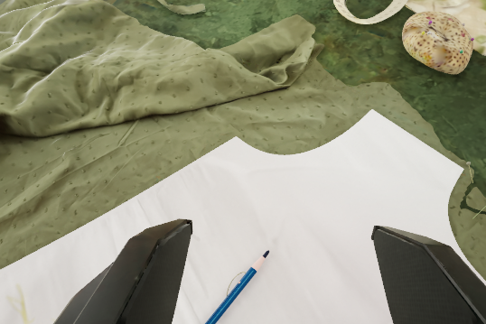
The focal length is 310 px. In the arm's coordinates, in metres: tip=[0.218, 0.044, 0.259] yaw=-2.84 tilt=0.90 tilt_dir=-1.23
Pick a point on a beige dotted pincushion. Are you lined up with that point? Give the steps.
Beige dotted pincushion: at (452, 54)
Going straight down, the gripper lands at: (280, 291)
Offset right in the picture ≈ 0.192 m
Offset up in the picture ≈ 0.264 m
Picture right, in the arm's axes = (cos(yaw), sin(yaw)) = (cos(-2.84), sin(-2.84)) = (-0.955, -0.297)
Picture up, in the arm's axes = (-sin(yaw), cos(yaw)) = (0.297, -0.955)
Move = offset right × picture right + offset up × picture up = 0.192 × (-0.955, -0.297) + 0.264 × (0.297, -0.955) = (-0.105, -0.309) m
Goal = tip + move = (0.218, 0.044) + (-0.105, -0.309) = (0.113, -0.265) m
Distance to move = √((-0.105)² + (-0.309)²) = 0.326 m
Lined up (within 0.02 m)? 0.326 ≥ 0.02, so no
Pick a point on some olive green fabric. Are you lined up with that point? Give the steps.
Olive green fabric: at (65, 106)
Going straight down, the gripper lands at: (280, 291)
Offset right in the picture ≈ -0.237 m
Offset up in the picture ≈ 0.188 m
Picture right, in the arm's axes = (cos(yaw), sin(yaw)) = (cos(-2.84), sin(-2.84)) = (-0.955, -0.297)
Picture up, in the arm's axes = (-sin(yaw), cos(yaw)) = (0.297, -0.955)
Move = offset right × picture right + offset up × picture up = -0.237 × (-0.955, -0.297) + 0.188 × (0.297, -0.955) = (0.282, -0.109) m
Goal = tip + move = (0.218, 0.044) + (0.282, -0.109) = (0.500, -0.065) m
Distance to move = √(0.282² + (-0.109)²) = 0.302 m
Lined up (within 0.02 m)? 0.302 ≥ 0.02, so no
